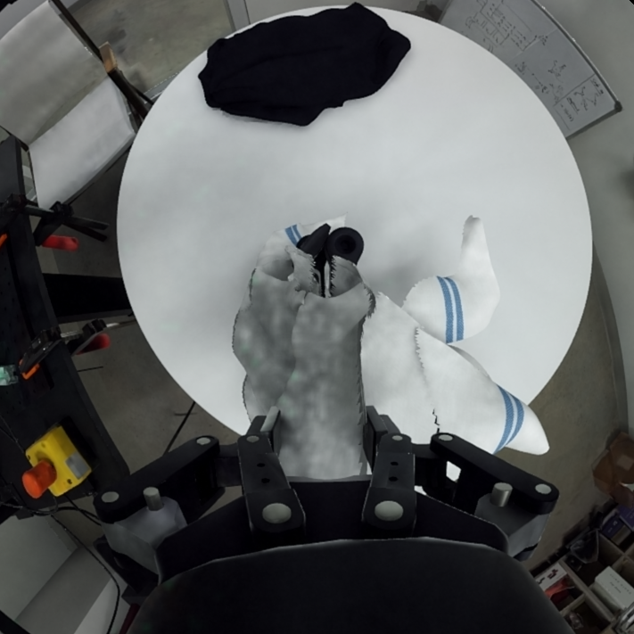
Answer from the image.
[INFO] point-to-point distance the armchair at [85, 162]–the emergency stop button at [49, 456] (inches): 35.1
[INFO] the black garment at [266, 75]/the emergency stop button at [49, 456] closer to camera: emergency stop button
[INFO] additional distance the armchair at [85, 162] beyond the surface at [485, 282] (inches): 17.3
[INFO] the surface at [409, 132] depth (from camera) (inches): 17.1
[INFO] camera range to the surface at [296, 212] (inches): 17.3
[INFO] range to the surface at [242, 266] (inches): 17.4
[INFO] the surface at [407, 195]-the surface at [97, 423] closer to camera: surface at [97, 423]
